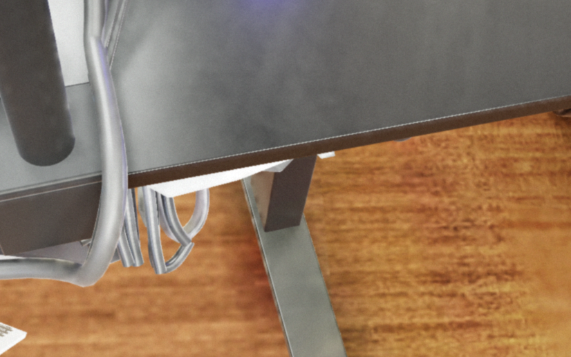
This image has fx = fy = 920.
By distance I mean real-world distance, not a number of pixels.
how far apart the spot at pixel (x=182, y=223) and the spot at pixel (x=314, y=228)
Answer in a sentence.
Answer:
The actual distance between the spot at pixel (x=182, y=223) and the spot at pixel (x=314, y=228) is close to 0.19 m.
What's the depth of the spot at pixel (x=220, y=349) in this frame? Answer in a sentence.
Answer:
Looking through the camera, the spot at pixel (x=220, y=349) is about 1.25 m away.
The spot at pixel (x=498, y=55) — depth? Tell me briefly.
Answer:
The depth of the spot at pixel (x=498, y=55) is 0.50 m.
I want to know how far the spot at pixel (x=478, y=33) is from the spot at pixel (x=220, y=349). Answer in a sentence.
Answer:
As the crow flies, the spot at pixel (x=478, y=33) to the spot at pixel (x=220, y=349) is 0.82 m.
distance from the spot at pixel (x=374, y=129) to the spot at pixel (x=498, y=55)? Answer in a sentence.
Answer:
Taking depth into account, the spot at pixel (x=374, y=129) and the spot at pixel (x=498, y=55) are 0.09 m apart.
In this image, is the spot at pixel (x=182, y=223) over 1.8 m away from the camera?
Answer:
no
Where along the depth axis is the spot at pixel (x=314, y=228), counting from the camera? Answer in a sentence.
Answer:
The spot at pixel (x=314, y=228) appears at a camera distance of 1.34 m.
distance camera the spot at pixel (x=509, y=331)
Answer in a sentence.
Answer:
In this image, the depth of the spot at pixel (x=509, y=331) is roughly 1.30 m.
